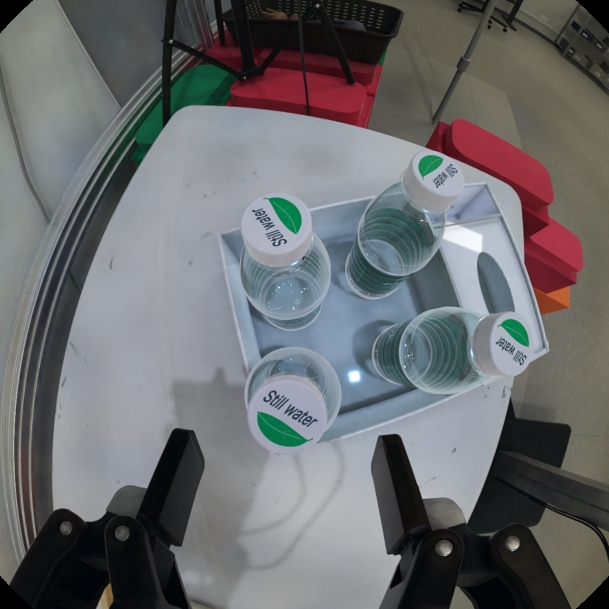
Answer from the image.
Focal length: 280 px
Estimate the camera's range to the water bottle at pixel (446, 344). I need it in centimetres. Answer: 14.4 centimetres
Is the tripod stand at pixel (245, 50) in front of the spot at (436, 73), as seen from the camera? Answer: yes
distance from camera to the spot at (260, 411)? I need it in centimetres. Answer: 10.3 centimetres
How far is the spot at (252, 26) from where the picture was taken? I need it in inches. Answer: 16.0 inches
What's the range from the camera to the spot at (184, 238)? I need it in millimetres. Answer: 322 millimetres
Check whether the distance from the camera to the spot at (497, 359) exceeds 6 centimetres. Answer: yes
